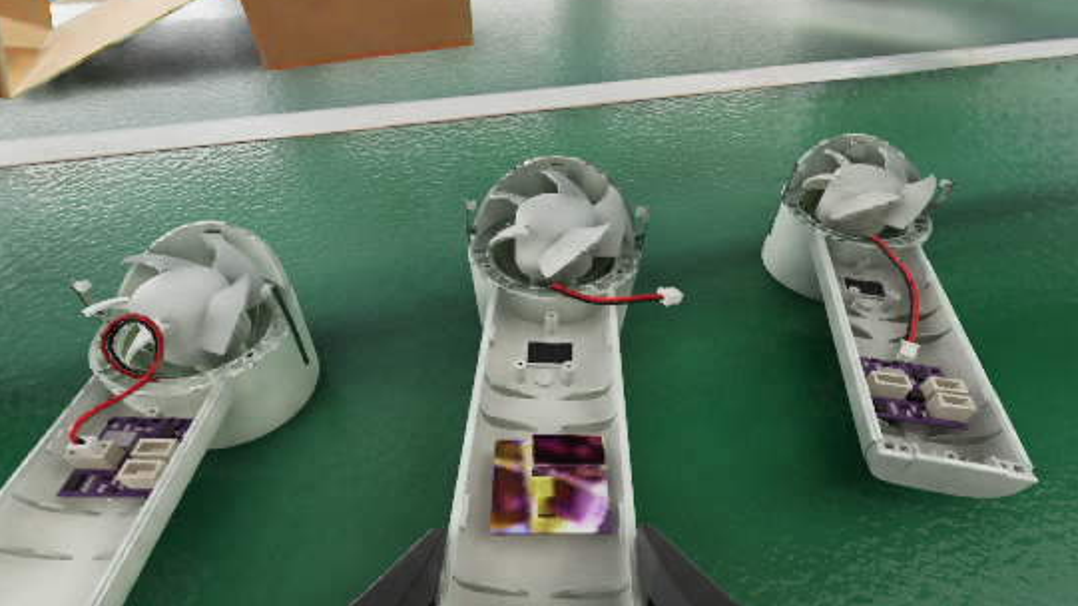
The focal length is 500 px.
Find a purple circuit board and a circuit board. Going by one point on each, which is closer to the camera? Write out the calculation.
Purple circuit board: at (895, 393), depth ≈ 16.0 cm
Circuit board: at (533, 501), depth ≈ 12.1 cm
Depths: 12.1 < 16.0
Answer: circuit board
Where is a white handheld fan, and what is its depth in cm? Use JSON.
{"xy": [582, 266], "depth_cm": 18.3}
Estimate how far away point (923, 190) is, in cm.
21.2
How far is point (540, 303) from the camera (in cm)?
16.9
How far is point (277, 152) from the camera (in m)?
0.331
